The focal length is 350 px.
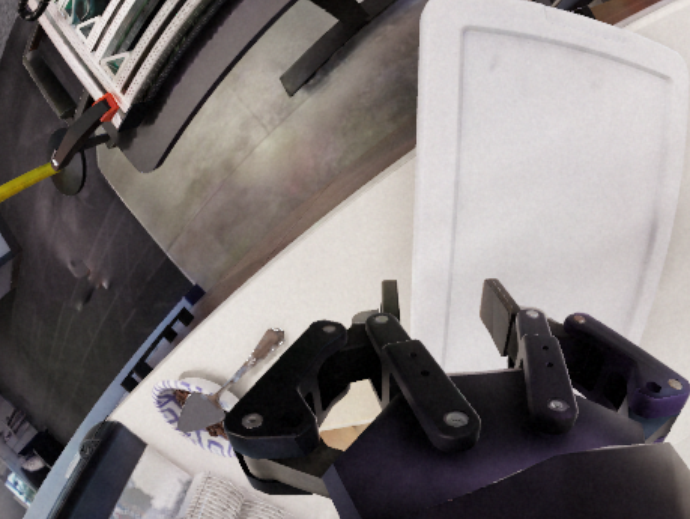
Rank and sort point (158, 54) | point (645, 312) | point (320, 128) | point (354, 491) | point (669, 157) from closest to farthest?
point (354, 491) → point (669, 157) → point (645, 312) → point (158, 54) → point (320, 128)

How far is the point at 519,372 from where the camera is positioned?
9.2 cm

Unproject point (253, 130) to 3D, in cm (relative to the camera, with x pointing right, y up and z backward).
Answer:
(-31.6, 43.2, -110.7)

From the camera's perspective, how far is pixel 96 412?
829 mm

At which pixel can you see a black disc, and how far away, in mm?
[69, 181], 1302 mm

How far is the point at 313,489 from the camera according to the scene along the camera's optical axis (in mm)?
74

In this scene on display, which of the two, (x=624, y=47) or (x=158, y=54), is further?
(x=158, y=54)

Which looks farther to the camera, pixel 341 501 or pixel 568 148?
pixel 568 148

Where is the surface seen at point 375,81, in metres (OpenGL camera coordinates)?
(0.077, 0.536, -0.968)

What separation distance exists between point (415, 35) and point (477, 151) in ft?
3.030

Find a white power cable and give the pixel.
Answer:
[568, 3]

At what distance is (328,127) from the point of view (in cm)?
106.0

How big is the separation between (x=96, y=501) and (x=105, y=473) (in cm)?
5.8

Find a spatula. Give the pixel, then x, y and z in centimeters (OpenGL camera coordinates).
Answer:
[199, 415], at (-17.6, -17.8, -36.2)

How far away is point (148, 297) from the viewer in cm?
157.3

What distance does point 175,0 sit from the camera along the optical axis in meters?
0.247

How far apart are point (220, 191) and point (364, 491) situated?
1300 mm

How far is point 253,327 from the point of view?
1.088 feet

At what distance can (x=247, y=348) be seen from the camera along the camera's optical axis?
34.8cm

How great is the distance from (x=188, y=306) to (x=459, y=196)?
139.1 cm
